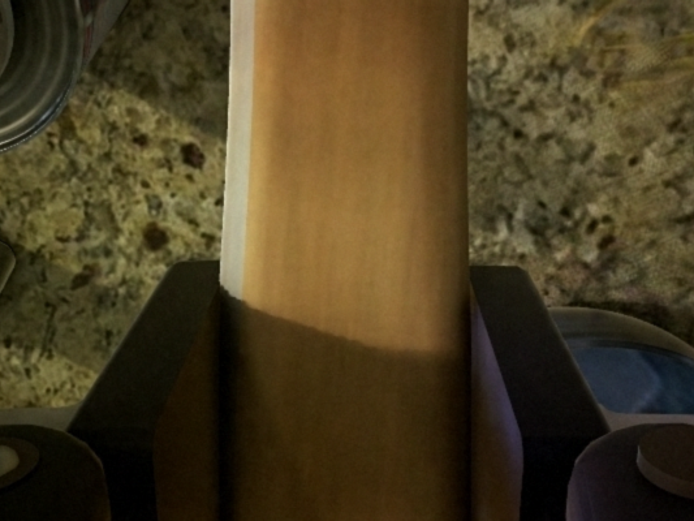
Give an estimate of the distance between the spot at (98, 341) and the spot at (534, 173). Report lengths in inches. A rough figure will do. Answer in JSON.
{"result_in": 8}
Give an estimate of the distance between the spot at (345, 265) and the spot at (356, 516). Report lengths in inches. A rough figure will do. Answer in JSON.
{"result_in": 1}
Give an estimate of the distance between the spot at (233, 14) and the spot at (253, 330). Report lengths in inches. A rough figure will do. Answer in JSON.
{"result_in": 1}
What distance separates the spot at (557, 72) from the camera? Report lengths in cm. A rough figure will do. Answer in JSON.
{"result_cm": 36}
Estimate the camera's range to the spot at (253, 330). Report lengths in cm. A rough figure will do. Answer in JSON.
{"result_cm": 8}
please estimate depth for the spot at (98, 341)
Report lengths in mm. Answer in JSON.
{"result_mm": 405}
